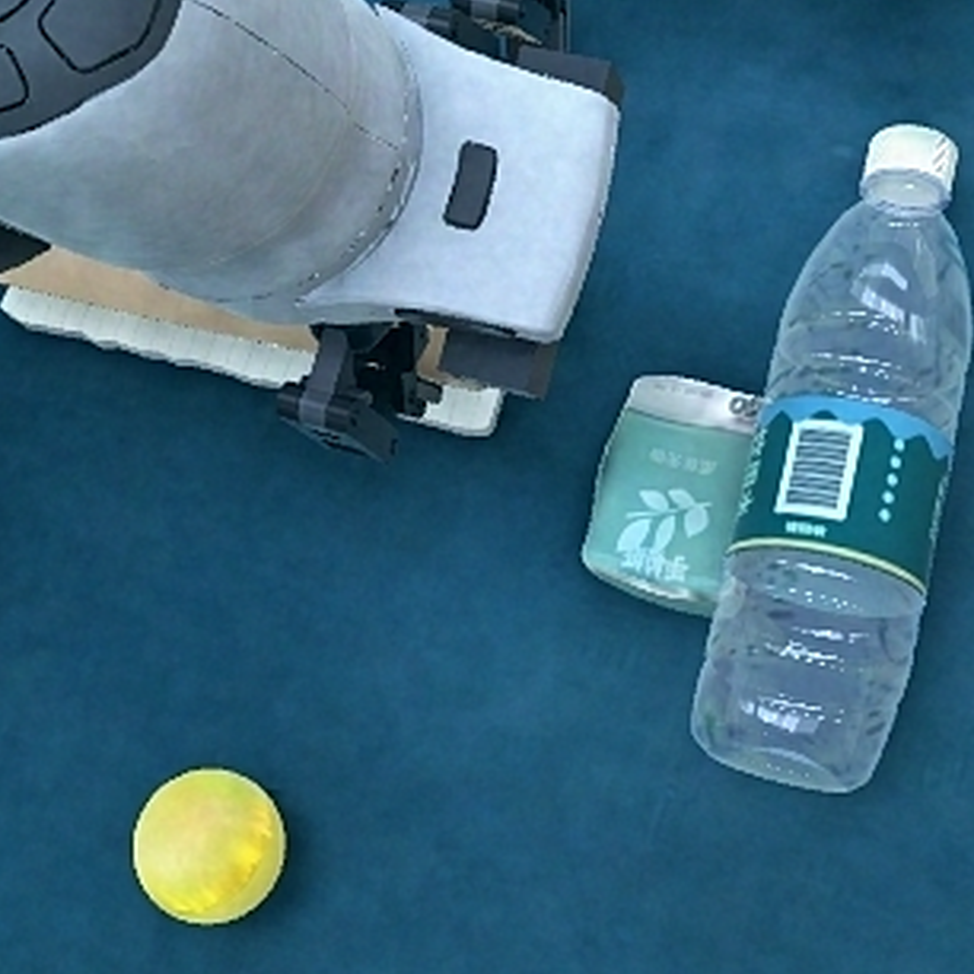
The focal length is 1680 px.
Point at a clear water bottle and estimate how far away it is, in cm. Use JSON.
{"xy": [822, 682], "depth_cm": 51.2}
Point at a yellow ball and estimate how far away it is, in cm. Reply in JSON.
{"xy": [198, 857], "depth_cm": 54.7}
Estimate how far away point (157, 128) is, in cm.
30.9
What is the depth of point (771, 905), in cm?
55.1
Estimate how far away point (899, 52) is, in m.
0.654
